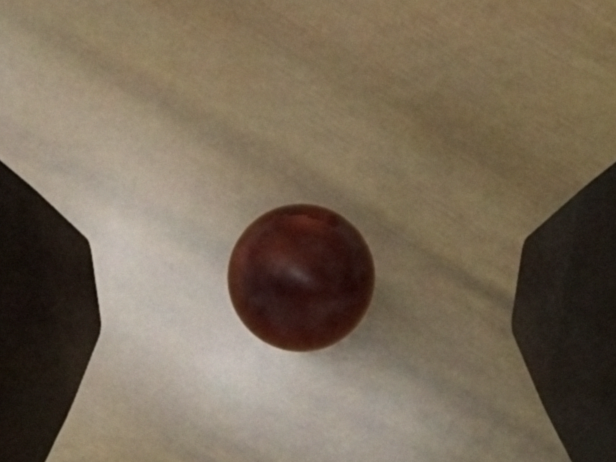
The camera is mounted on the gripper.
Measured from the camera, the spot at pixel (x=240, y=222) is 16 cm away.
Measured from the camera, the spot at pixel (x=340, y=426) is 15 cm away.
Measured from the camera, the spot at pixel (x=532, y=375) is 8 cm away.
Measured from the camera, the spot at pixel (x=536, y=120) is 16 cm away.
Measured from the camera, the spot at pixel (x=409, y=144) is 16 cm away.
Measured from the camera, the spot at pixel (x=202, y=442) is 15 cm away.
